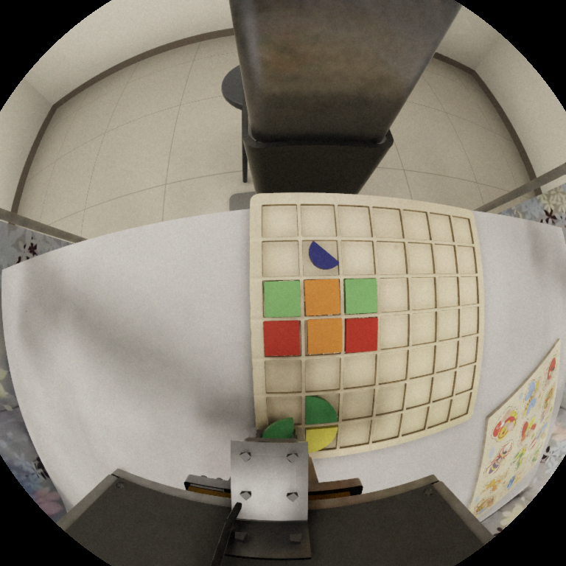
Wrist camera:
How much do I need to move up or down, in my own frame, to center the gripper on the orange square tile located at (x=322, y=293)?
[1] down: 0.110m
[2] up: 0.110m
2
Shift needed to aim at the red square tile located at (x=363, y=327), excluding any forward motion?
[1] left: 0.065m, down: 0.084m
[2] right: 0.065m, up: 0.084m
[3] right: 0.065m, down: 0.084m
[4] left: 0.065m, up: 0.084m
2
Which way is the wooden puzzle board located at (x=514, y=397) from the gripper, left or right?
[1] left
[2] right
2
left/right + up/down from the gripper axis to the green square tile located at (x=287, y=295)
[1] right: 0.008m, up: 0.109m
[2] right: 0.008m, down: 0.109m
1
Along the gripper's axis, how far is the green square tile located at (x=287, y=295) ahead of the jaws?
0.007m
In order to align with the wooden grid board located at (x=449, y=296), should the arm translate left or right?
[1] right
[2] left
1
